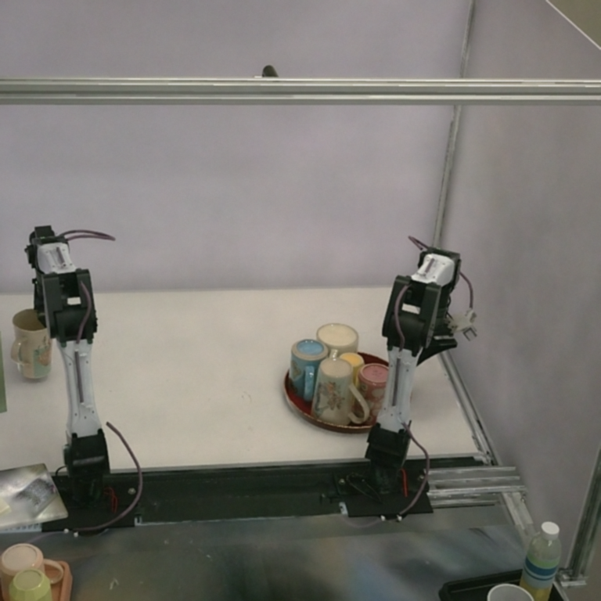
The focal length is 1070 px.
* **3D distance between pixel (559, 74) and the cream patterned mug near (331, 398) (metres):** 0.8
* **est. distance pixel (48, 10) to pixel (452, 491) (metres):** 1.4
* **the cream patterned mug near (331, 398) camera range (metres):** 2.4
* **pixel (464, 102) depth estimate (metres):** 1.5
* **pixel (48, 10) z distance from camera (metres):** 2.4
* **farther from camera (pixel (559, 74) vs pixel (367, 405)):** pixel (367, 405)
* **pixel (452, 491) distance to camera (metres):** 2.3
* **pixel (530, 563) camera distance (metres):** 2.0
